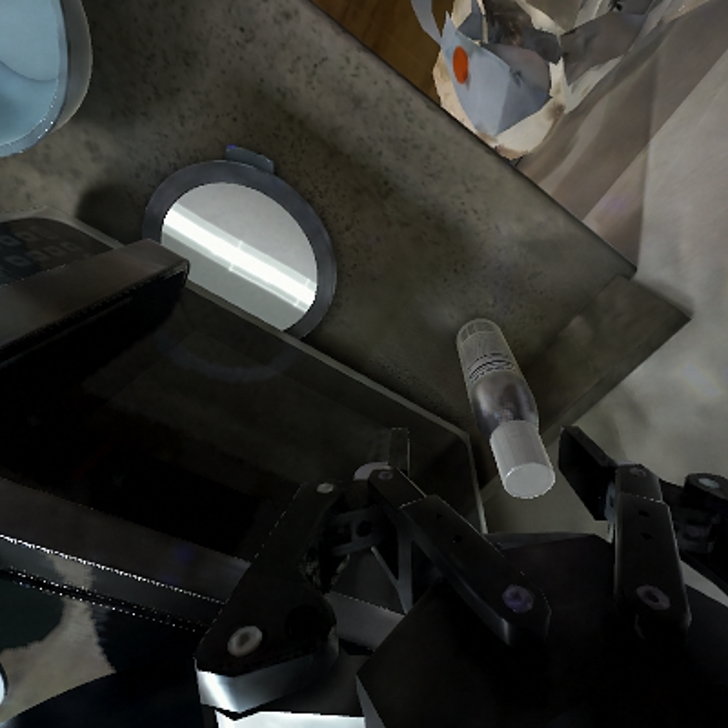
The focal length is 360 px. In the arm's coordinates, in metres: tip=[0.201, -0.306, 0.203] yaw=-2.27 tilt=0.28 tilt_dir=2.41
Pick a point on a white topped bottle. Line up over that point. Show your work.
White topped bottle: at (481, 361)
Going straight down, the gripper lands at: (442, 282)
Gap right in the picture ≈ 0.030 m
Gap up in the picture ≈ -0.044 m
Picture right, in the arm's axes = (cos(yaw), sin(yaw)) = (cos(-2.27), sin(-2.27)) = (-0.644, -0.765)
Picture up, in the arm's axes = (-sin(yaw), cos(yaw)) = (0.765, -0.644)
Move = gap right · picture right + gap up · picture up = 0.030 · (-0.644, -0.765) + (-0.044) · (0.765, -0.644) = (-0.053, 0.005) m
Goal = tip + move = (0.201, -0.306) + (-0.053, 0.005) = (0.148, -0.301) m
Distance to move = √((-0.053)² + 0.005²) = 0.053 m
Lined up already (within 0.02 m)? 0.053 ≥ 0.02, so no
